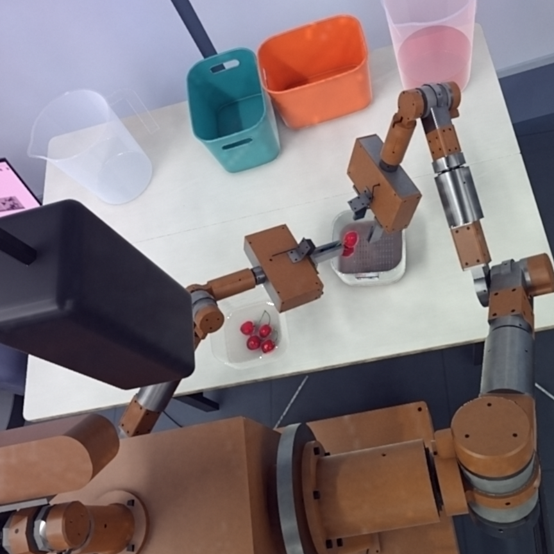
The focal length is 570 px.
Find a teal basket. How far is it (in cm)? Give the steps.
Position in the image: (236, 137)
Edges: (213, 55), (247, 169)
Apparent size = sqrt((247 - 213)**2 + (169 - 55)**2) = 119 px
Physical size ~ 28.2 cm
Depth = focal length * physical size / apparent size = 570 * 28.2 / 119 = 135.1 cm
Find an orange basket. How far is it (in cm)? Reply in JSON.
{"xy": [337, 72], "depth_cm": 144.4}
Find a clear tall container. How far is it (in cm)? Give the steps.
Position in the image: (97, 152)
Edges: (75, 180), (129, 89)
Apparent size = sqrt((129 - 75)**2 + (180 - 89)**2) = 106 px
Physical size ~ 24.4 cm
Depth = focal length * physical size / apparent size = 570 * 24.4 / 106 = 131.2 cm
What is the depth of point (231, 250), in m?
1.317
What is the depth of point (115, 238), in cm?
38.2
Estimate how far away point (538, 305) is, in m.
1.111
